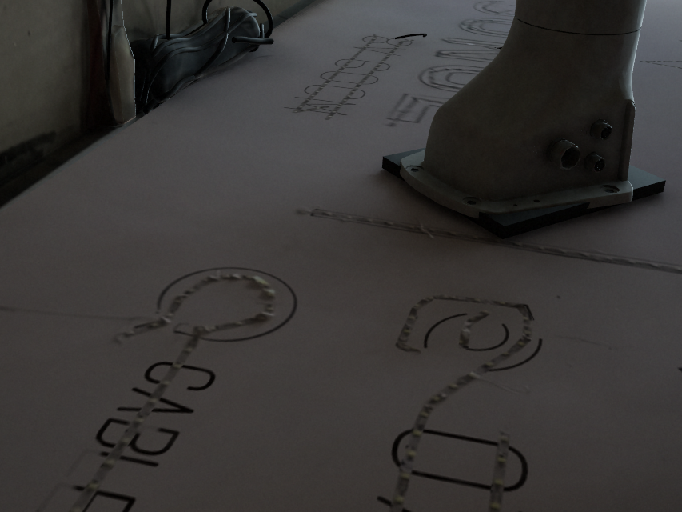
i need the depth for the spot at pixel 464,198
Roughly 71cm.
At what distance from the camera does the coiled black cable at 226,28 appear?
The camera is 109cm from the coiled black cable at 226,28.
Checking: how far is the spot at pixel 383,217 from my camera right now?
It's roughly 70cm from the lens.
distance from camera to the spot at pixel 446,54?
Around 119cm.
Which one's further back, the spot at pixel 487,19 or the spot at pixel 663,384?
The farther one is the spot at pixel 487,19.
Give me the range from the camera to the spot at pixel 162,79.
About 94cm from the camera.
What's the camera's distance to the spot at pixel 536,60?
About 71cm from the camera.
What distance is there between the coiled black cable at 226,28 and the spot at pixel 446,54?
About 32cm apart.
